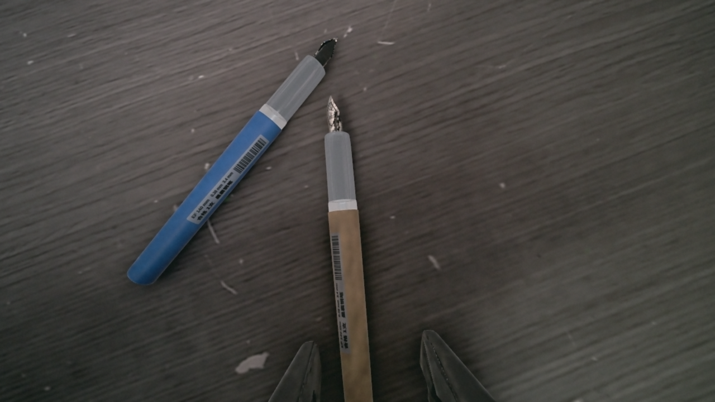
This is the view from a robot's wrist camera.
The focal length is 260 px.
**How far is the blue pen at (220, 186) from the end of the gripper fingers?**
8.4 centimeters

**For point (638, 195), what's the left/right correction for the gripper?**
11.3 centimeters to the right

**Point (146, 4) sits on which side of the fingers, left or right?**
left

**What forward distance along the tool axis separates the fingertips from the tan pen at (350, 237)?**
1.7 centimeters

**Looking at this frame, how far are the fingertips from point (358, 105)?**
9.9 centimeters

